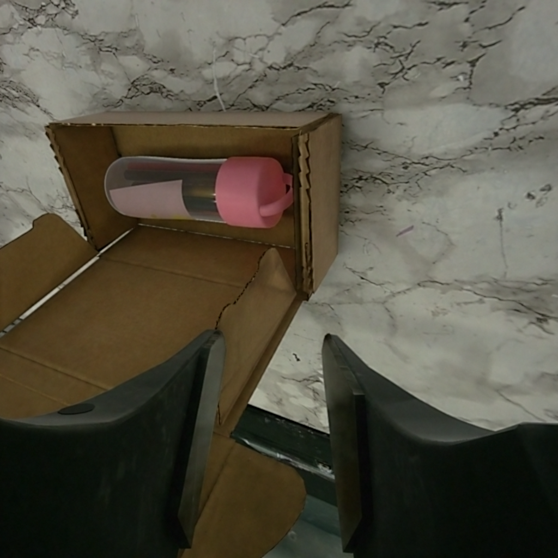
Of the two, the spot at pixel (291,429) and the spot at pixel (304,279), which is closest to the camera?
spot at pixel (304,279)

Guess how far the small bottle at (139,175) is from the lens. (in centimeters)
24.4

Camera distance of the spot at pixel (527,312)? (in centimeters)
22.3

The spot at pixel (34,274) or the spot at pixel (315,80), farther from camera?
spot at pixel (34,274)

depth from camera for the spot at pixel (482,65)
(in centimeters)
17.2

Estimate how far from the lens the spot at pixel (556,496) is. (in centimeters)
2.8

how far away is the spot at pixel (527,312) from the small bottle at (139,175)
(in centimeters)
25.8

